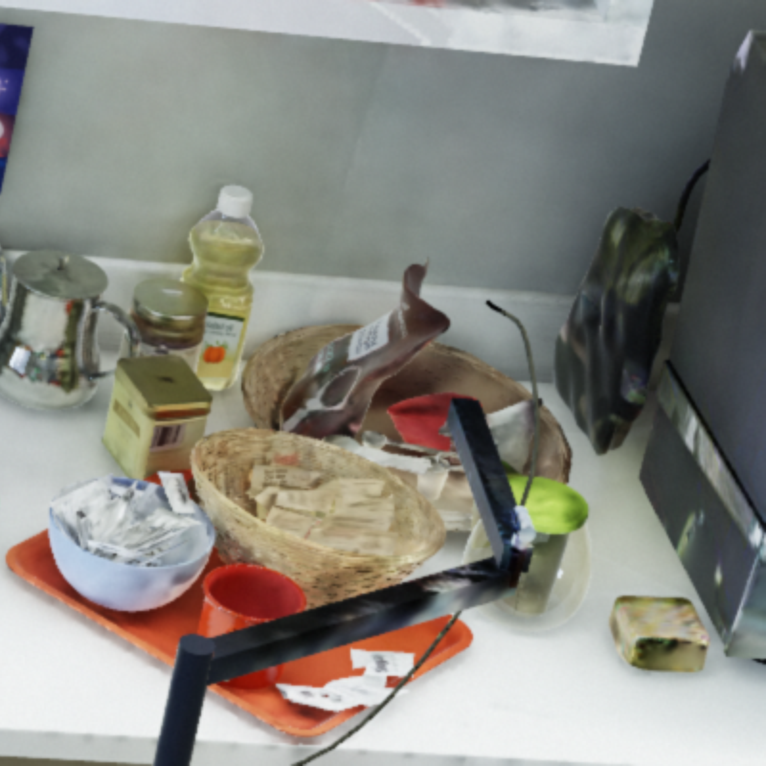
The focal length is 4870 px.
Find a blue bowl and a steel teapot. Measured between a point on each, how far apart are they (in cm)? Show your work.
Blue bowl: at (136, 544), depth ≈ 430.7 cm
Steel teapot: at (52, 359), depth ≈ 458.7 cm
Gap across the image ≈ 18.4 cm
Depth gap = 458.7 - 430.7 = 28.0 cm
Straight-line distance = sqrt(gap across the image^2 + depth gap^2) = sqrt(18.4^2 + 28.0^2) = 33.5 cm
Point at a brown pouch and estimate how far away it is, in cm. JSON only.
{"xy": [393, 343], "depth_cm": 457.9}
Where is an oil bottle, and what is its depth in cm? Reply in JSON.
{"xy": [230, 293], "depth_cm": 464.9}
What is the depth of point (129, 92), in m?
4.608
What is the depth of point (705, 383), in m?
4.529
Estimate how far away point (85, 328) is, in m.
4.587
